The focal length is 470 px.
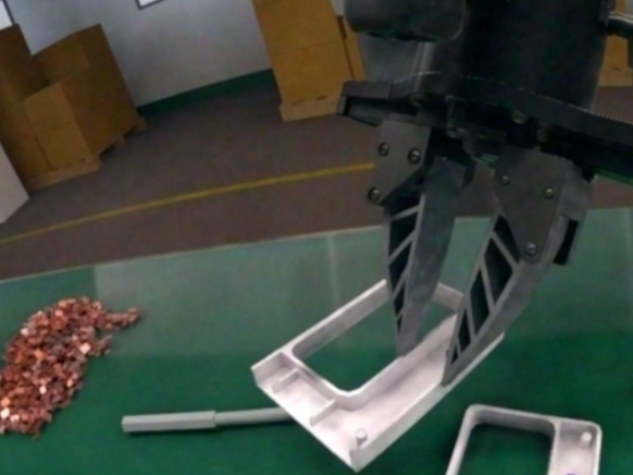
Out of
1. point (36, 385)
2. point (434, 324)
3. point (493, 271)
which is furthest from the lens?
point (36, 385)

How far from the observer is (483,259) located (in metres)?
0.15

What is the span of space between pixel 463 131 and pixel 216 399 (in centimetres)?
19.5

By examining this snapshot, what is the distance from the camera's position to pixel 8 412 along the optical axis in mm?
267

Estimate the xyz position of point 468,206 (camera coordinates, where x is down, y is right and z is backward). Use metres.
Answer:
(-0.037, 0.171, -0.507)

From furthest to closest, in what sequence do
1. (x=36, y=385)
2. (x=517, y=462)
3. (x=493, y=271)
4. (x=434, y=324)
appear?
1. (x=36, y=385)
2. (x=434, y=324)
3. (x=517, y=462)
4. (x=493, y=271)

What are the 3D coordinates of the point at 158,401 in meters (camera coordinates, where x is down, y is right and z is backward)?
(0.097, -0.095, -0.256)

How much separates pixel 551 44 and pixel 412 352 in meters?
0.13

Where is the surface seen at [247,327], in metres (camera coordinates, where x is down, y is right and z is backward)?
(0.058, -0.045, -0.296)

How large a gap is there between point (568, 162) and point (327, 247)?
9.54 inches

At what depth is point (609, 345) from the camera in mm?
212

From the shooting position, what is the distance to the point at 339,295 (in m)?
0.30

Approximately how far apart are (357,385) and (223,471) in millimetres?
83

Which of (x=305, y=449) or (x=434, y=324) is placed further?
(x=434, y=324)

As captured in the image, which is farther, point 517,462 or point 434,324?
point 434,324

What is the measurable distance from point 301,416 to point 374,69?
0.36 metres

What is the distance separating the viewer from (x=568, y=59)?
0.12 m

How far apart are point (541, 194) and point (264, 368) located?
12.9 cm

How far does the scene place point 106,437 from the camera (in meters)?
0.24

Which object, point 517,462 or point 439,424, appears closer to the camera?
point 517,462

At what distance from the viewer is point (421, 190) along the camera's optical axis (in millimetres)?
168

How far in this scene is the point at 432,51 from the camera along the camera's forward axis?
0.462 feet

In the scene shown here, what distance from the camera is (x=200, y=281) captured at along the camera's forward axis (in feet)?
1.17
